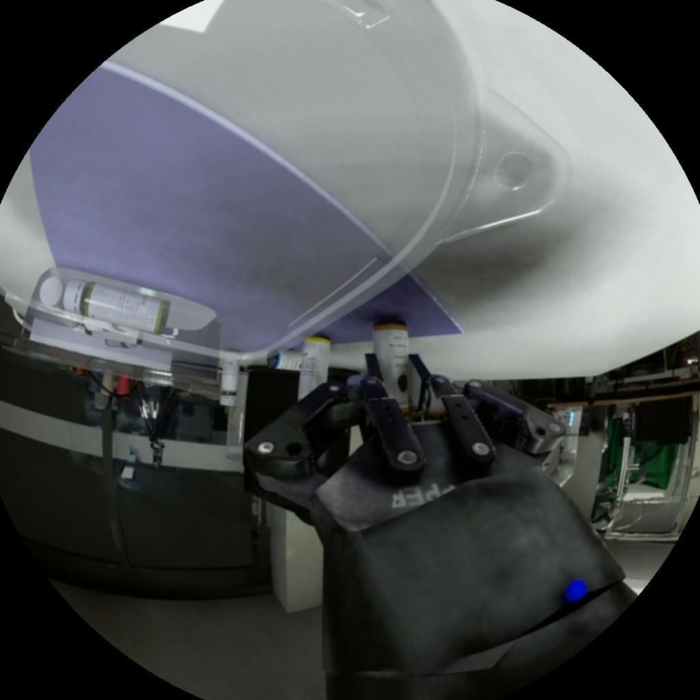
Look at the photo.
Input: Depth reading at the spot at x=407, y=361? Answer in a sentence.
Output: It's about 0.165 meters away.
Input: Please compare the spot at x=425, y=566 and the spot at x=384, y=482 and say which is nearer to the camera. Tell me briefly.
Output: Looks like the spot at x=425, y=566.
Input: What's the depth of the spot at x=327, y=520 in this frame? Answer in a sentence.
Output: The camera is 0.061 meters from the spot at x=327, y=520.
